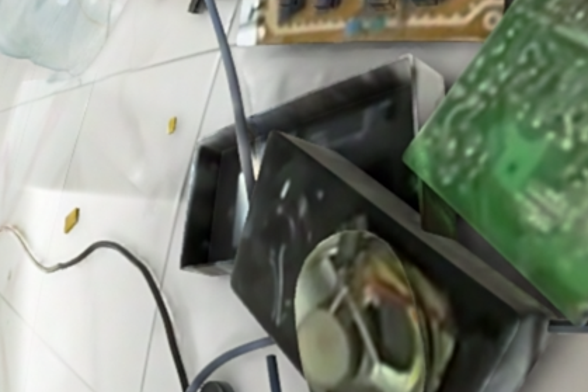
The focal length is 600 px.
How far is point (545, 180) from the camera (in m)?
0.225
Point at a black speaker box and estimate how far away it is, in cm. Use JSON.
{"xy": [378, 337], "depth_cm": 22.5}
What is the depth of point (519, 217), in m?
0.228
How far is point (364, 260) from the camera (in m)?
0.237
